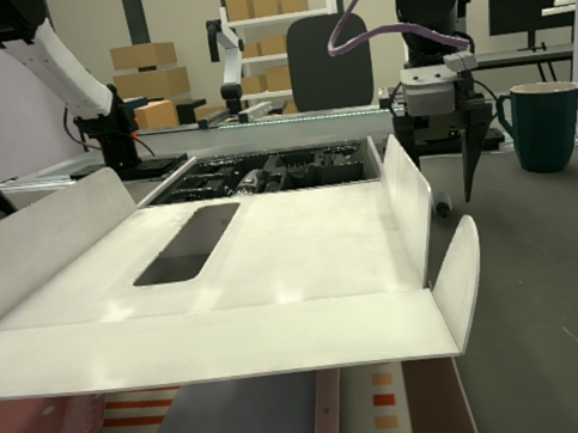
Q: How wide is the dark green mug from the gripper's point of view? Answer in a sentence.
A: To grasp the dark green mug, the gripper must open about 10.4 centimetres.
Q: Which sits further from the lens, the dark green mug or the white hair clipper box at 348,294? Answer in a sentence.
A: Between the white hair clipper box at 348,294 and the dark green mug, the object deeper in the scene is the dark green mug.
